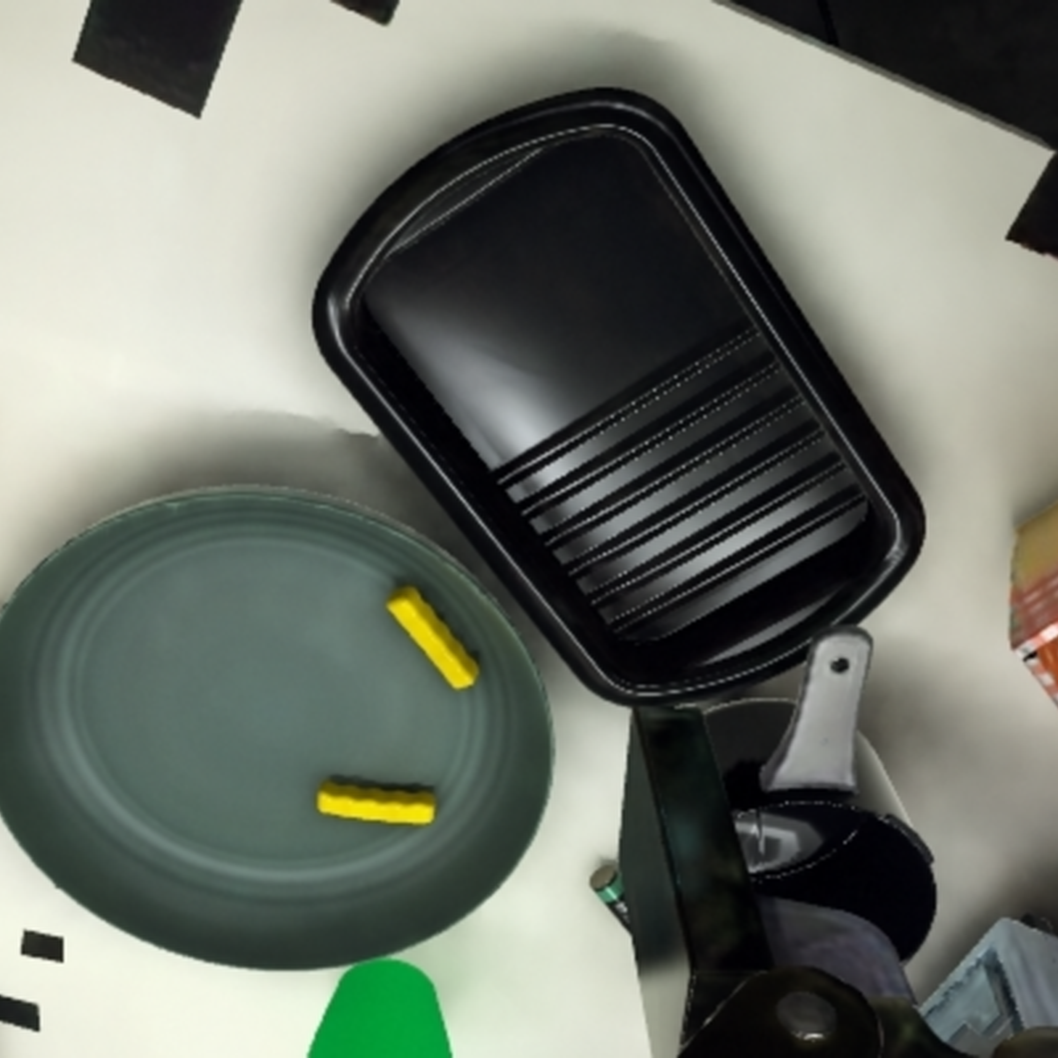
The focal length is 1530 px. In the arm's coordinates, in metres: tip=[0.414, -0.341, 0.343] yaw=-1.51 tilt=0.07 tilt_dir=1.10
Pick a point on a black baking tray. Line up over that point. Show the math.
Black baking tray: pixel (543, 398)
Where the gripper would land: (410, 23)
Gap right in the picture ≈ 0.053 m
Gap up in the picture ≈ -0.143 m
Picture right, in the arm's axes = (cos(yaw), sin(yaw)) = (cos(-1.51), sin(-1.51)) = (0.061, -0.998)
Picture up, in the arm's axes = (-sin(yaw), cos(yaw)) = (0.998, 0.061)
Move = gap right × picture right + gap up × picture up = 0.053 × (0.061, -0.998) + (-0.143) × (0.998, 0.061) = (-0.139, -0.062) m
Target = tip + move = (0.414, -0.341) + (-0.139, -0.062) = (0.275, -0.403) m
Distance to move = √((-0.139)² + (-0.062)²) = 0.152 m
Lined up to begin with (within 0.02 m)? 0.152 ≥ 0.02, so no
